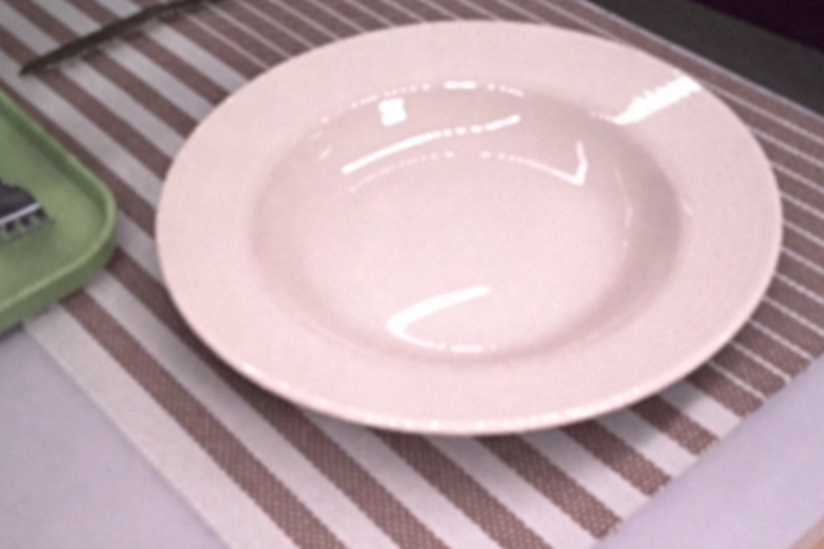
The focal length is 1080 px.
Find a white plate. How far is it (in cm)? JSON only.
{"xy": [563, 198], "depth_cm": 40.8}
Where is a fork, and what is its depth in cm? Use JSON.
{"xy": [6, 200], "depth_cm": 43.0}
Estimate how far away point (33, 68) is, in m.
0.497
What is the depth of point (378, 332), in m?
0.369
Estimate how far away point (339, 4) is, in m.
0.526
